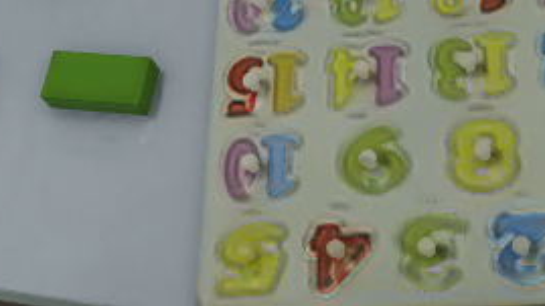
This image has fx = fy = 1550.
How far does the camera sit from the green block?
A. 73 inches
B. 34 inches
B.
